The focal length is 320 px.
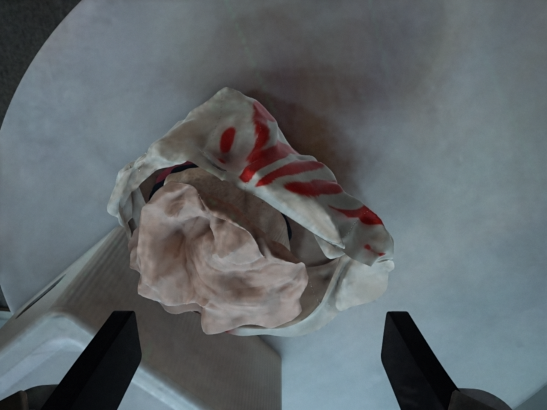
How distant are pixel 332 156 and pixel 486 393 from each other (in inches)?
14.20

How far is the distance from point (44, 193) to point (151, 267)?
0.238m

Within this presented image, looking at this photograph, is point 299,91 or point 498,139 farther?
point 498,139

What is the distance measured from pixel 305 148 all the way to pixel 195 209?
0.186 meters

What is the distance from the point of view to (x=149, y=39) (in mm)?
360

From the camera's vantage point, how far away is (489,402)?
0.078 m

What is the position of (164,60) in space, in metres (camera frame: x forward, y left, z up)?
(0.369, 0.127, 0.168)

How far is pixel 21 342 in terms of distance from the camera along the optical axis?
1.044ft

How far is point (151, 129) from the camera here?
400 millimetres

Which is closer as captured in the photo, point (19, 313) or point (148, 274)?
point (148, 274)

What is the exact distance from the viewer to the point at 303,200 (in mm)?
264

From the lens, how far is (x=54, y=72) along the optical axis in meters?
0.370

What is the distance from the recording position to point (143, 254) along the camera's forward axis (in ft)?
1.024

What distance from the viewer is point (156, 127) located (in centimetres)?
40.0

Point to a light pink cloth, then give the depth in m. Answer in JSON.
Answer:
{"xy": [177, 257], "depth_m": 0.318}

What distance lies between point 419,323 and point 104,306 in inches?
19.24

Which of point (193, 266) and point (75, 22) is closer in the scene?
point (193, 266)

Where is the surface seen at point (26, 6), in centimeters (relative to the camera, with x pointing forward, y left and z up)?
(96.1, 74.7, 60.1)
